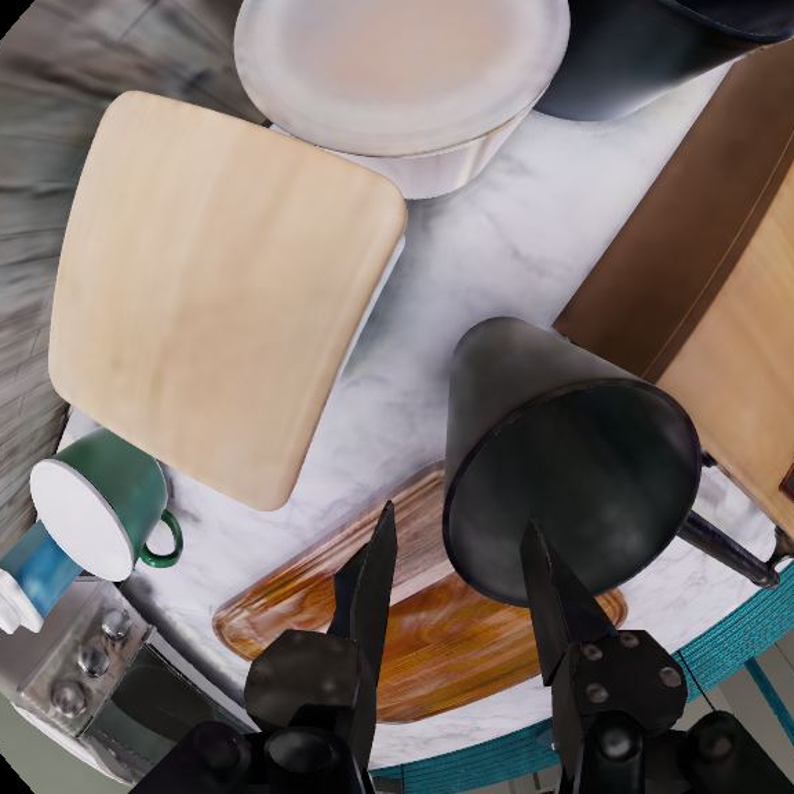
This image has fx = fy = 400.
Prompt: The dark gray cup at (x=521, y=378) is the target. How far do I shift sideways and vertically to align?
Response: Right 0.02 meters and up 0.05 meters

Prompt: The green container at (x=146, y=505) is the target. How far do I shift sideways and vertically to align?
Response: Left 0.24 meters and down 0.08 meters

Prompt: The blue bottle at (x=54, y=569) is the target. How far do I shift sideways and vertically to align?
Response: Left 0.36 meters and down 0.13 meters

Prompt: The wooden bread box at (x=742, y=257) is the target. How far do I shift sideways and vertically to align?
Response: Right 0.11 meters and up 0.09 meters

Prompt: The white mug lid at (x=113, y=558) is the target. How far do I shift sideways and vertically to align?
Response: Left 0.26 meters and down 0.11 meters

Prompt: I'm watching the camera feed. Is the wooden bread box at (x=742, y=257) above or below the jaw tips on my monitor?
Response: Above

